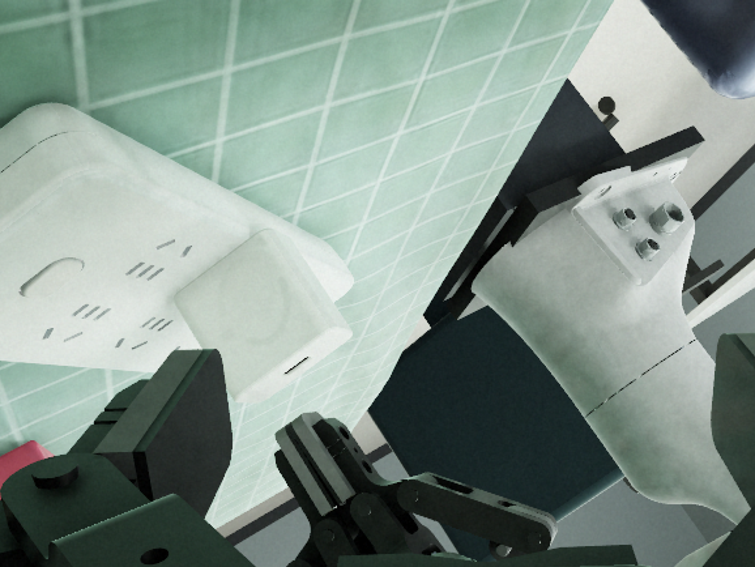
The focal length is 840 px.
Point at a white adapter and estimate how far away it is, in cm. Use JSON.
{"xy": [259, 280], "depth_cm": 33.2}
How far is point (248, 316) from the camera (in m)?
0.331
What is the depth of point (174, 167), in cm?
30.1
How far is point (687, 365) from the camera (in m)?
0.636
